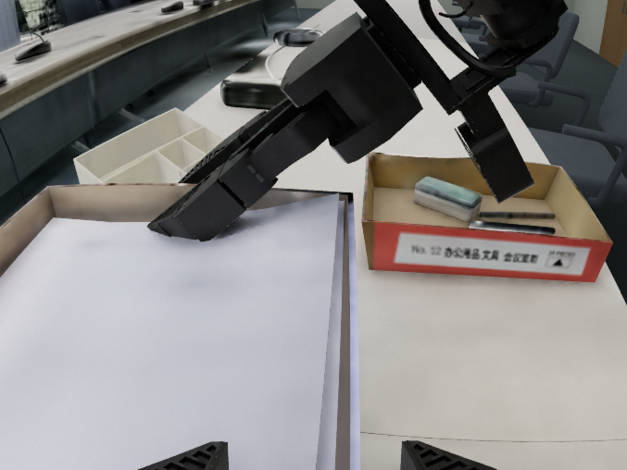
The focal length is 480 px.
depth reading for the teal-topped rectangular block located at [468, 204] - 0.669 m
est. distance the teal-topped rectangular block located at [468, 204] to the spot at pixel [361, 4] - 0.489 m
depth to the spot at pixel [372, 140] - 0.240 m
